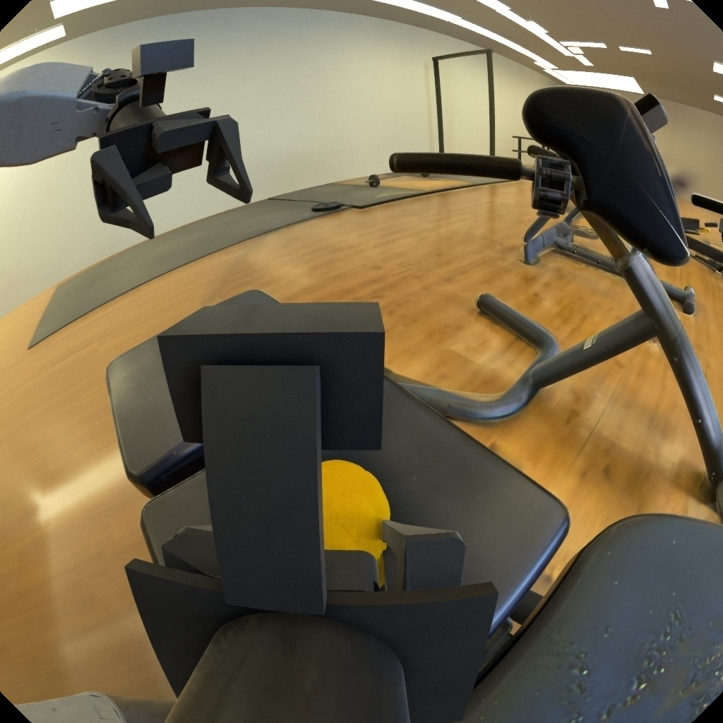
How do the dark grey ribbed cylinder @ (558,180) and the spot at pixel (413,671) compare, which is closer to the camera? The spot at pixel (413,671) is in front.
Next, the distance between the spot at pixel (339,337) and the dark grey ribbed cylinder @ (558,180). It's about 19.6 in.
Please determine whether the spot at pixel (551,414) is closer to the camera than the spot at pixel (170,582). no
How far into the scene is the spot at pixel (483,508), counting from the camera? Somewhere near 7.4 in.
